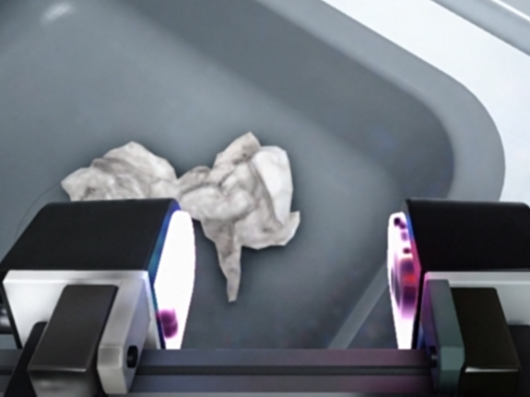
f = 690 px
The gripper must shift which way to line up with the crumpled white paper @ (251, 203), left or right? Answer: Left, that's it.
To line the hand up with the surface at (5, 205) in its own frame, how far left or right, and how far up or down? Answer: To center the surface at (5, 205) on the tool axis, the gripper moves 11.6 cm to the left and 6.7 cm down.
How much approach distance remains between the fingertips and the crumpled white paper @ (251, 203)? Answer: The crumpled white paper @ (251, 203) is 8.9 cm ahead.
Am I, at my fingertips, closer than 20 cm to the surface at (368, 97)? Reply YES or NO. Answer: YES
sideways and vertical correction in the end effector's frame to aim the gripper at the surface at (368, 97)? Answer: The in-plane displacement from the gripper axis to the surface at (368, 97) amounts to 2.4 cm to the right and 1.9 cm down.
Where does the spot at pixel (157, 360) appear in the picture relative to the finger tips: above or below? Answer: The spot at pixel (157, 360) appears below the finger tips in the picture.
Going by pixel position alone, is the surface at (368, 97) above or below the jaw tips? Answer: In the image, the surface at (368, 97) is above the jaw tips.
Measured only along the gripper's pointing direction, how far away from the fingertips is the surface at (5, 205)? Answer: About 9.5 cm, forward only.
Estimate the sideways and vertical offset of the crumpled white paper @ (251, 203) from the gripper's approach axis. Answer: The sideways and vertical offset from the gripper's axis to the crumpled white paper @ (251, 203) is 1.9 cm to the left and 6.1 cm down.
